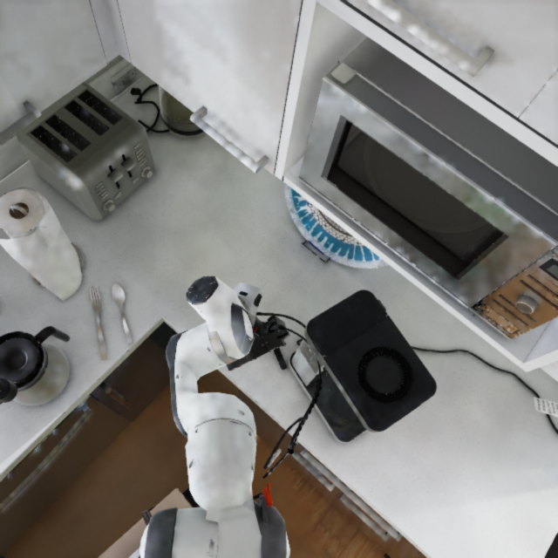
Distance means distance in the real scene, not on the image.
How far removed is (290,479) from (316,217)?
1202mm

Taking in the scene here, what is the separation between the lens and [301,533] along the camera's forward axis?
2037 mm

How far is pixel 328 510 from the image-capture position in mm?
2077

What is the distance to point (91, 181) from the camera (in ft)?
4.290

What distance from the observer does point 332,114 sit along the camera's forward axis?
29.86 inches

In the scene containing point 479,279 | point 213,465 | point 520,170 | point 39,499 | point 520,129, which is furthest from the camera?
point 39,499

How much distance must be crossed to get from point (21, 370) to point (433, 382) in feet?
2.919

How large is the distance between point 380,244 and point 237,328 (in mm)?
320

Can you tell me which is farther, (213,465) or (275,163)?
(275,163)

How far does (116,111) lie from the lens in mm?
1365

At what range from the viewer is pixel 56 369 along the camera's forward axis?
1.206 metres

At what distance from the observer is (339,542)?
6.684ft

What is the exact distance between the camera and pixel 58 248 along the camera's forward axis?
124.1 cm

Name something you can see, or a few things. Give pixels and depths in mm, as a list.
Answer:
- silver coffee carafe [40, 389]: 1177 mm
- silver toaster [75, 131]: 1333 mm
- white paper towel roll [62, 263]: 1273 mm

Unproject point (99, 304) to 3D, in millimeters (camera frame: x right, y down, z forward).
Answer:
(-482, 69, 1365)

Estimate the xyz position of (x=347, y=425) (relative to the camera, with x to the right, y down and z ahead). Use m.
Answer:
(0.173, 0.368, 1.277)

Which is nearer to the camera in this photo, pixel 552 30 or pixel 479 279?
pixel 552 30

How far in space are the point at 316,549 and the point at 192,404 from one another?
4.857 feet
